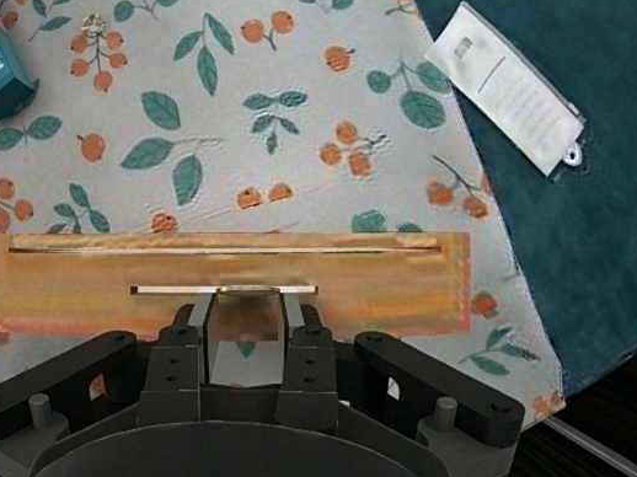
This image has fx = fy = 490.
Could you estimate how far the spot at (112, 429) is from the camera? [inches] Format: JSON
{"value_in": 3.6}

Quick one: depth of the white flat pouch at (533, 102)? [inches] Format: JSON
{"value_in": 17.5}

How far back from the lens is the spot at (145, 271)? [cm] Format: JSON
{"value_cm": 19.4}

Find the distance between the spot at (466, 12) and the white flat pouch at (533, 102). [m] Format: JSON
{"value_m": 0.110}

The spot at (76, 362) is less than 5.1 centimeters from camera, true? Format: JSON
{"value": false}

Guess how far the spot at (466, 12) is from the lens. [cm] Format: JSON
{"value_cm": 44.0}

